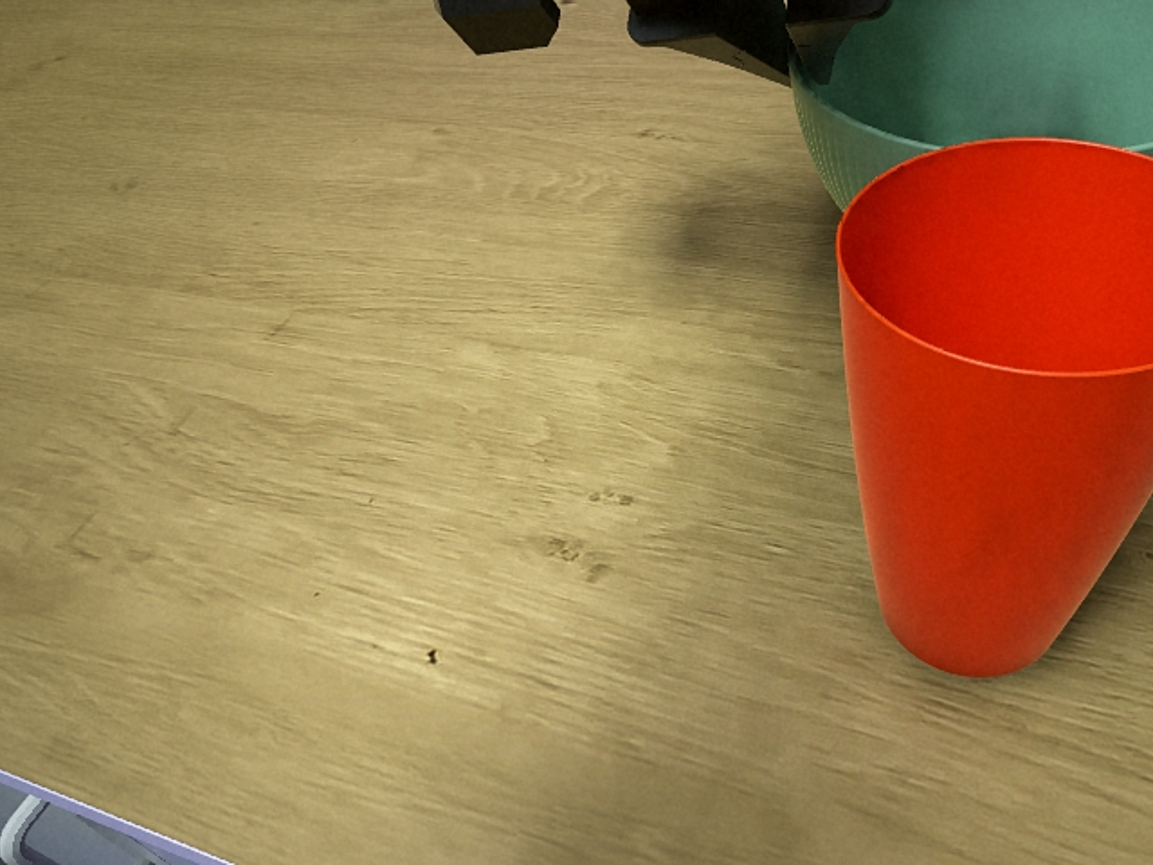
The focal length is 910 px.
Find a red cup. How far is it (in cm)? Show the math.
Position in the image: (1033, 296)
Opposite edges: (873, 578), (1114, 146)
Apparent size = √((1114 − 873)² + (578 − 146)²) = 495 px
True size ≈ 11.8 cm
Depth = focal length × true size ÷ apparent size = 910 × 11.8 ÷ 495 = 21.7 cm
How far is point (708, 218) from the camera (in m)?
0.43
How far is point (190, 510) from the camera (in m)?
0.34
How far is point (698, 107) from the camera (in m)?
0.51
